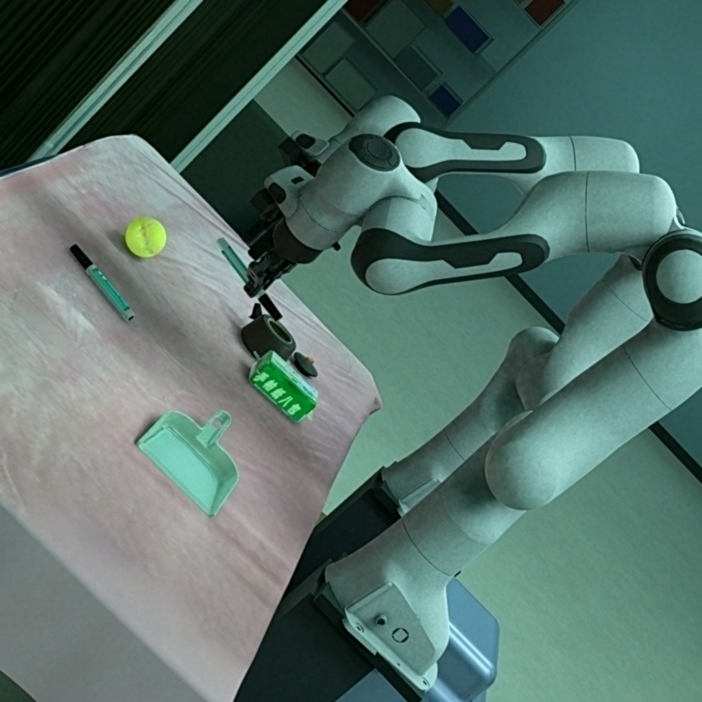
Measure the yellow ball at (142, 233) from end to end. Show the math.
True size ≈ 6.6 cm
Edge pixels: (131, 222), (160, 251)
Size in pixels = √((160 − 131)² + (251 − 222)²) = 41 px
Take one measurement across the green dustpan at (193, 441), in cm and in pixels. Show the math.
True size ≈ 13.9 cm
Edge pixels: (165, 413), (236, 482)
Size in pixels = √((236 − 165)² + (482 − 413)²) = 99 px
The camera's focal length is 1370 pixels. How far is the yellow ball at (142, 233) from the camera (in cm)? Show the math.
Depth = focal length × true size / size in pixels = 1370 × 6.6 / 41 = 220.5 cm
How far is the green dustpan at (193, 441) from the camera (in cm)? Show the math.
Depth = focal length × true size / size in pixels = 1370 × 13.9 / 99 = 192.4 cm
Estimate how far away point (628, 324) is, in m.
2.268
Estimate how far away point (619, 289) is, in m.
2.257
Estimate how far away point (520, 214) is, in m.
1.791
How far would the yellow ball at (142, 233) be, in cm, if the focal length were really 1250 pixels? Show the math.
Depth = focal length × true size / size in pixels = 1250 × 6.6 / 41 = 201.2 cm
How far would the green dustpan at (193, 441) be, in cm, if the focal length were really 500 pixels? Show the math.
Depth = focal length × true size / size in pixels = 500 × 13.9 / 99 = 70.2 cm
